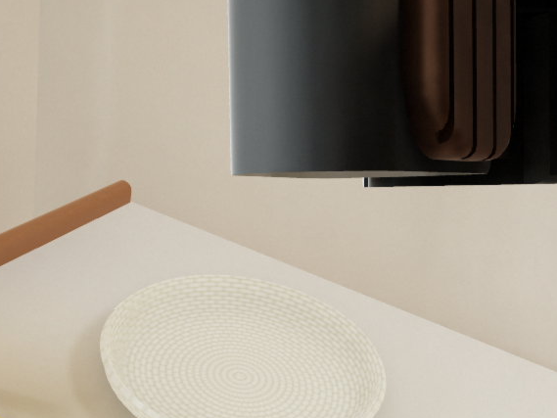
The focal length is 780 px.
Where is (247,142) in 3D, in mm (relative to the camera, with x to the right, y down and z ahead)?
(-2, -4, 47)

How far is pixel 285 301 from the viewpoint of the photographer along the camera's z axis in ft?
1.912

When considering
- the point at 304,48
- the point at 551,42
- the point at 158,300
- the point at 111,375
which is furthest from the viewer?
the point at 158,300

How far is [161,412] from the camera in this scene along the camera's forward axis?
46.3 cm

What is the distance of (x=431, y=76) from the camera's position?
0.047 metres

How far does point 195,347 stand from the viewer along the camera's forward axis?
1.747 ft

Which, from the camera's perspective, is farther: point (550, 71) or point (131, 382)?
point (131, 382)

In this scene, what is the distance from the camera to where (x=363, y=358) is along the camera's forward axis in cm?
53.4

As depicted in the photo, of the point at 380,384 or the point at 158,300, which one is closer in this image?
the point at 380,384

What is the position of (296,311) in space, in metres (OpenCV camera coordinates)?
(0.013, 0.077, 0.580)

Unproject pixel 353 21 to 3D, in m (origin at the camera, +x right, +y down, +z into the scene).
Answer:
(0.004, -0.011, 0.045)

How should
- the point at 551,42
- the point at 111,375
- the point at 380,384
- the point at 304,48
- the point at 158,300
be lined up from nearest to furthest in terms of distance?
the point at 304,48, the point at 551,42, the point at 111,375, the point at 380,384, the point at 158,300

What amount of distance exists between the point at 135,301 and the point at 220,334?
0.065 meters

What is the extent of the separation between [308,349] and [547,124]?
500 millimetres

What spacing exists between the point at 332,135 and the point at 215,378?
47.6 cm

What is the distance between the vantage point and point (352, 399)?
0.507 meters

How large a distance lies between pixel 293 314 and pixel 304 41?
0.542 meters

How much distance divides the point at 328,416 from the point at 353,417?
0.053 ft

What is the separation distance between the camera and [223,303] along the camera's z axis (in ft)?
1.902

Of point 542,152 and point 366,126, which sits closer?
point 366,126

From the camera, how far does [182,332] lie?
1.790 ft

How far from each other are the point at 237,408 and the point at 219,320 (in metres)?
0.097

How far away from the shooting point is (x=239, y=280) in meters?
0.583
